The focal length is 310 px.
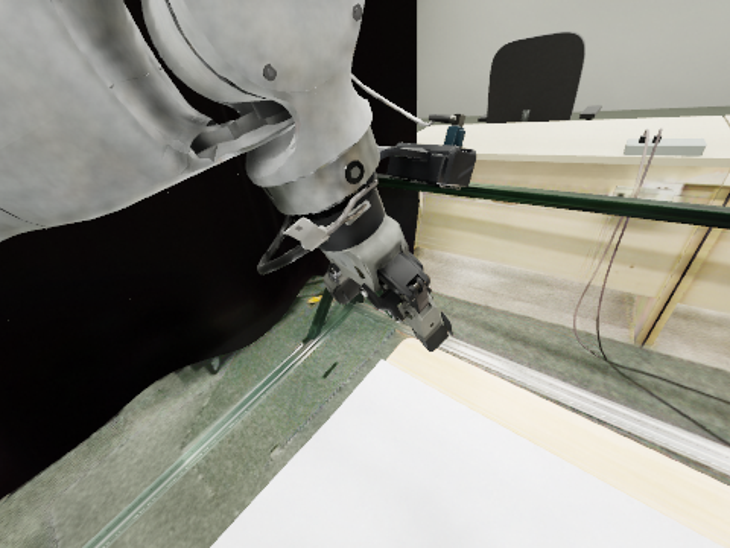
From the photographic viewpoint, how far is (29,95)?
10.6cm

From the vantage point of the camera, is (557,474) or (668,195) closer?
(557,474)

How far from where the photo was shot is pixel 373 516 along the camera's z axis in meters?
0.38

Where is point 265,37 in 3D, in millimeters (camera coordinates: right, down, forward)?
(-36, -84, 105)

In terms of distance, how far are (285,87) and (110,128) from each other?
8.0cm

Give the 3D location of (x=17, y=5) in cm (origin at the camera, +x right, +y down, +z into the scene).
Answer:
(-12.3, -9.4, 9.3)

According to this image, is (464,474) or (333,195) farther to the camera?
(464,474)

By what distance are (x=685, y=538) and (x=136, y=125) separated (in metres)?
0.60

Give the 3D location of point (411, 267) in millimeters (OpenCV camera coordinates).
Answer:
(29, -4, 214)

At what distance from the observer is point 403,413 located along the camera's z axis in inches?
19.18

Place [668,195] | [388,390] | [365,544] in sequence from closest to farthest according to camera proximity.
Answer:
[365,544] < [388,390] < [668,195]

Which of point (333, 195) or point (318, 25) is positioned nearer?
point (318, 25)

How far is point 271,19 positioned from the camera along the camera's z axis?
10.4 cm

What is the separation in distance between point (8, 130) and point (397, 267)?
0.675ft

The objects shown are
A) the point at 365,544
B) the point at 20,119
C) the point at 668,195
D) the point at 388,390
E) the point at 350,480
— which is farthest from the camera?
the point at 668,195

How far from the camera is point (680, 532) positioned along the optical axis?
0.37 meters

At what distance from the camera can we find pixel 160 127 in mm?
137

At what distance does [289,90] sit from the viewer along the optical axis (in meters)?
0.12

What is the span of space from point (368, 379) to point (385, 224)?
0.40m

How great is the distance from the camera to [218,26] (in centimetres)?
9.6

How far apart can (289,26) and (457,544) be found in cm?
48.0

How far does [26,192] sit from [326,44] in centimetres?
15.4

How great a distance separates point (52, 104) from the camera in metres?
0.11
